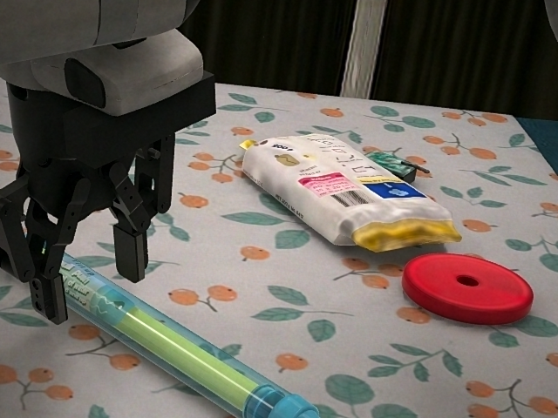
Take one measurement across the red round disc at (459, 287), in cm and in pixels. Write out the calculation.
Actual size ~ 9.7 cm
Endpoints: (401, 276), (532, 302)
Size in the image = sqrt((532 - 401)**2 + (302 - 276)**2) = 134 px
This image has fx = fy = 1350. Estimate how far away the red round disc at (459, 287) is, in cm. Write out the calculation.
Depth = focal length * actual size / size in the image = 1350 * 9.7 / 134 = 97.7 cm
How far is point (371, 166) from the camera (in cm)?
114.5
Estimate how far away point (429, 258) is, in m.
1.03
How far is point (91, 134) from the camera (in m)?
0.72
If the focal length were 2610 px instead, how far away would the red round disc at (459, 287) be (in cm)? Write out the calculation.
Depth = focal length * actual size / size in the image = 2610 * 9.7 / 134 = 188.9 cm
